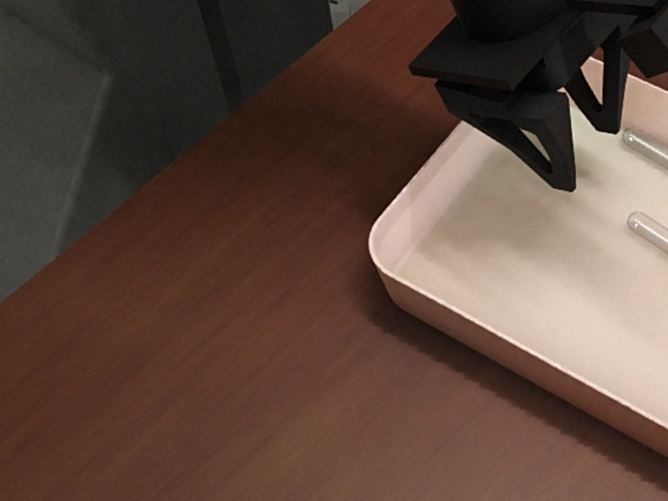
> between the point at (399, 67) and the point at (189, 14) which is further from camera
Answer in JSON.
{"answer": "point at (189, 14)"}
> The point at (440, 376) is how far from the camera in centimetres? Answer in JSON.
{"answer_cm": 69.2}
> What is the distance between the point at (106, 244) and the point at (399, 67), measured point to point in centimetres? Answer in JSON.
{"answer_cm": 20.8}
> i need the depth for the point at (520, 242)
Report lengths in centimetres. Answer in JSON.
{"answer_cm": 72.7}
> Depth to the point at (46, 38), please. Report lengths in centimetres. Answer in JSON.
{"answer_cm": 122.8}
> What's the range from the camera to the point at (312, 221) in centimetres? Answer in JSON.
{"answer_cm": 75.7}
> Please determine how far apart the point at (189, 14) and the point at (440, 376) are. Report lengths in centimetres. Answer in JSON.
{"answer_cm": 38.2}
